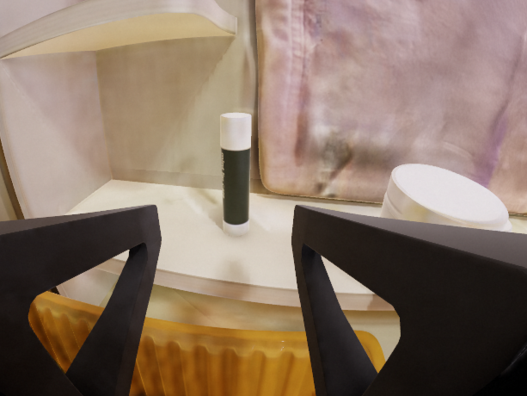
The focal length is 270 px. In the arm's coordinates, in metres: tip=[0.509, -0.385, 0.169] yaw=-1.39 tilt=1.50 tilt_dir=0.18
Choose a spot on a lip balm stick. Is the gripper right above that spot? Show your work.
Lip balm stick: at (241, 161)
Spot straight below the gripper: (228, 352)
Gap right in the image ≈ 0.005 m
Gap up in the image ≈ 0.055 m
Image right, in the arm's axes = (cos(yaw), sin(yaw)) = (cos(-1.39), sin(-1.39)) = (0.180, -0.984)
Image up, in the arm's axes = (-sin(yaw), cos(yaw)) = (0.984, 0.180)
Move = gap right · image right + gap up · image up = 0.005 · (0.180, -0.984) + 0.055 · (0.984, 0.180) = (0.055, 0.005) m
Goal = tip + move = (0.509, -0.385) + (0.055, 0.005) = (0.564, -0.380) m
Length of the move = √(0.055² + 0.005²) = 0.055 m
Lined up (within 0.02 m)? 0.055 ≥ 0.02, so no
